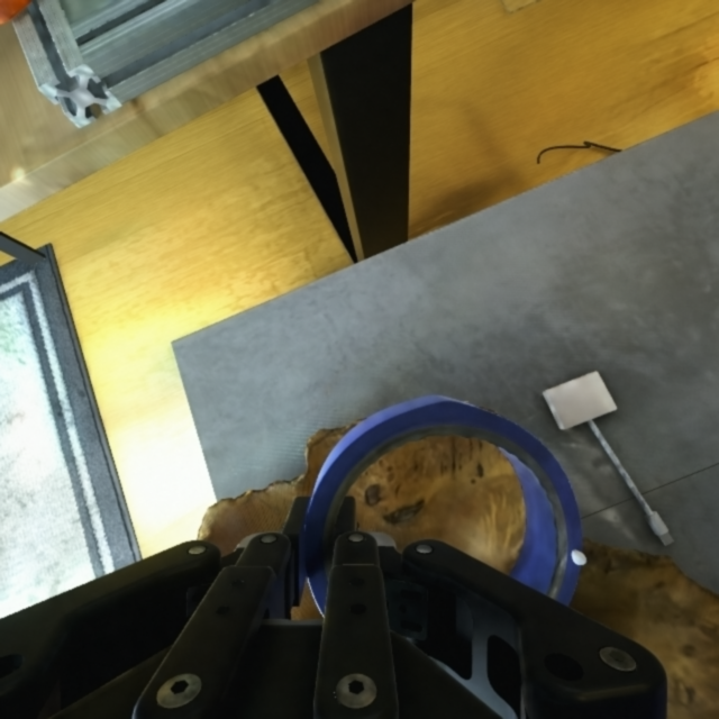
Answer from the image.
Query: please estimate depth for the spot at pixel <163, 244>
A rough figure will do.
Result: 48 in
Query: Would the white rectangular block @ <573, 404> be more than 20 in from the camera in this shot? Return a boolean.
Result: false
Query: For my depth test, please say which of the spot at pixel <229, 102> and the blue masking tape @ <545, 495> is the farther object.
Result: the spot at pixel <229, 102>
Query: What's nearer the camera in this picture, the spot at pixel <28, 321> or the spot at pixel <187, 1>?
Result: the spot at pixel <187, 1>
Query: The spot at pixel <325, 39> is less than 27 in from camera, true? Return a boolean.
Result: true
Query: how far away is the spot at pixel <591, 112> from the camera in this shot
A rough figure will do.
Result: 45 in
Query: Can you tell how far the spot at pixel <451, 255> is from the camera? A rough figure will do.
Result: 12 in
